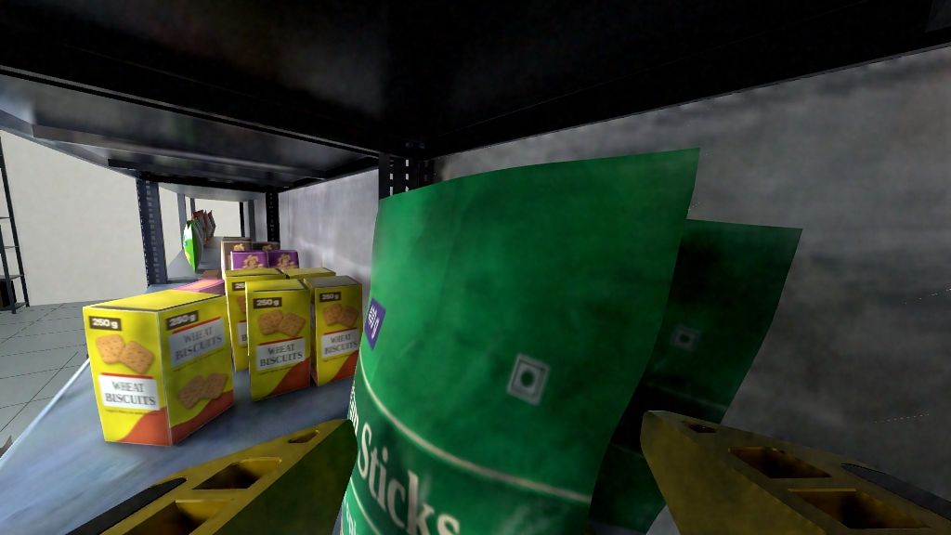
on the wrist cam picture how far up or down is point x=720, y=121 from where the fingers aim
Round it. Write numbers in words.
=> Up: four inches
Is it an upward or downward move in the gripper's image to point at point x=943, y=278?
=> Up
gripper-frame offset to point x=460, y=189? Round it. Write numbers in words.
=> Left: zero inches, up: three inches, forward: one inch
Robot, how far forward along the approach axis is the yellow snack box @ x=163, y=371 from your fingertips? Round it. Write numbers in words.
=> Eight inches
